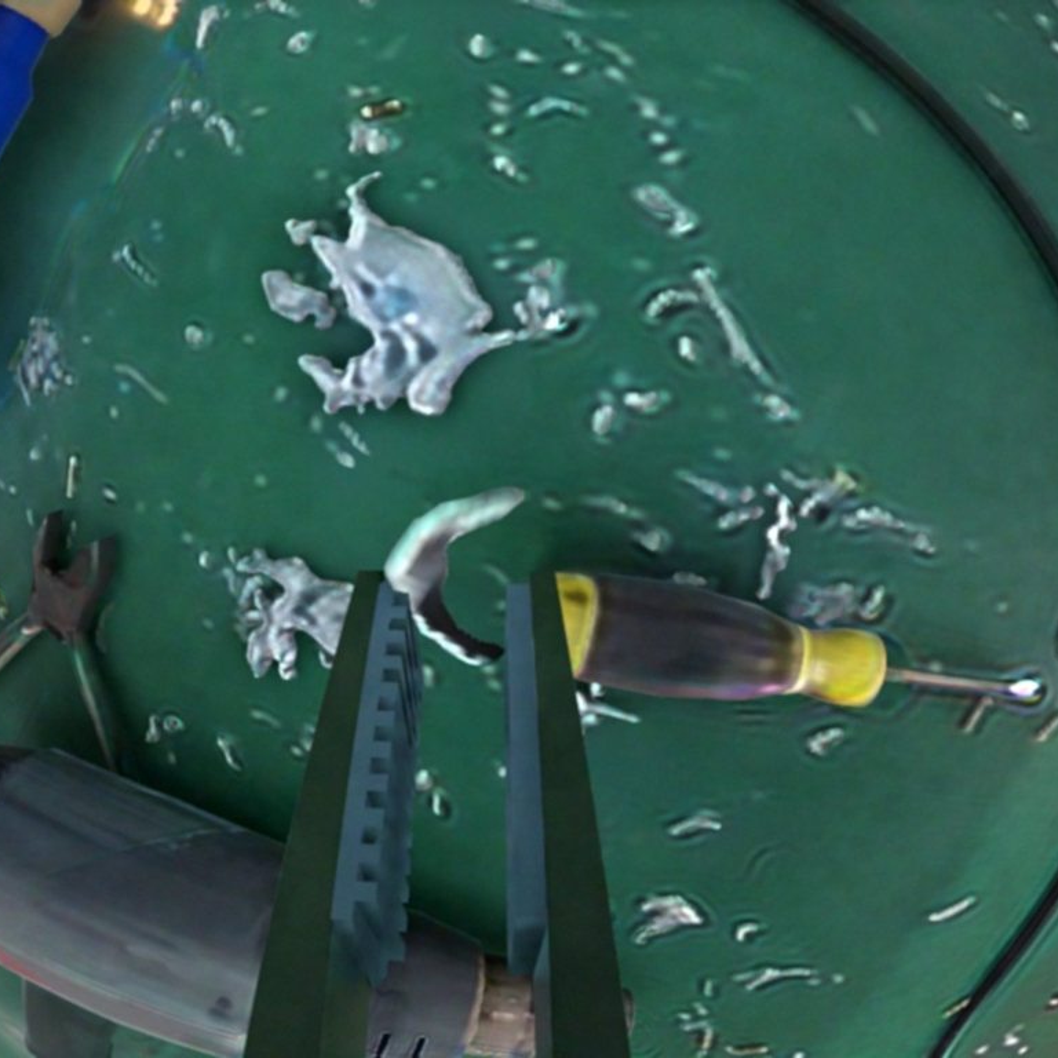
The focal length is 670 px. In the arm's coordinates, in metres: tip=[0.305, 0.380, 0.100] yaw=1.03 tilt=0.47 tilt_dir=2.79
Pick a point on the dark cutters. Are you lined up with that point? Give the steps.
Dark cutters: at (59, 612)
Going straight down, the gripper lands at: (500, 520)
Error right in the picture ≈ -0.139 m
Error up in the picture ≈ -0.030 m
Picture right, in the arm's axes = (cos(yaw), sin(yaw)) = (cos(1.03), sin(1.03)) = (0.515, 0.857)
Picture up, in the arm's axes = (-sin(yaw), cos(yaw)) = (-0.857, 0.515)
Move = error right × picture right + error up × picture up = -0.139 × (0.515, 0.857) + (-0.030) × (-0.857, 0.515) = (-0.046, -0.135) m
Target = tip + move = (0.305, 0.380) + (-0.046, -0.135) = (0.259, 0.245) m
Length of the move = √((-0.046)² + (-0.135)²) = 0.143 m
Lined up (within 0.02 m)? 0.143 ≥ 0.02, so no
